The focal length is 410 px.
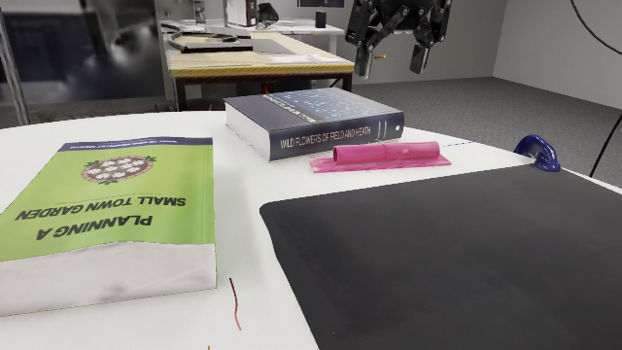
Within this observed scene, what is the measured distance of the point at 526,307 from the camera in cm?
31.8

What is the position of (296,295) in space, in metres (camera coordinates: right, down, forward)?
(-0.011, 0.096, 0.326)

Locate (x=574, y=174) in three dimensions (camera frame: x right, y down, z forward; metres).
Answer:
(0.359, -0.001, 0.558)

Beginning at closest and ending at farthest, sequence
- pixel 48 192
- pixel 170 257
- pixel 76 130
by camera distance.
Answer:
pixel 170 257 < pixel 48 192 < pixel 76 130

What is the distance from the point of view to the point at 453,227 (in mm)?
424

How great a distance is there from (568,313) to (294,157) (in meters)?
0.379

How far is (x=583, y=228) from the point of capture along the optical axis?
1.403 ft

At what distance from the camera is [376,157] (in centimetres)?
56.4

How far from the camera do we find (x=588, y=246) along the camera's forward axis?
398mm

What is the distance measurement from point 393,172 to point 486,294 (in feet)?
0.815

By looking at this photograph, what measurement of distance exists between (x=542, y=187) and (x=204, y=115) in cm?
58.4

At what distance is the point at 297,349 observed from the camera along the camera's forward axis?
28.0cm

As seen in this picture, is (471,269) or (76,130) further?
(76,130)

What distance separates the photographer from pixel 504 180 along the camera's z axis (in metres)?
0.536

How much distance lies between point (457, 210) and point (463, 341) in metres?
0.198

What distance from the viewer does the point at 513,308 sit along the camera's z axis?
0.317 metres

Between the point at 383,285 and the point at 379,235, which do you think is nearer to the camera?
the point at 383,285
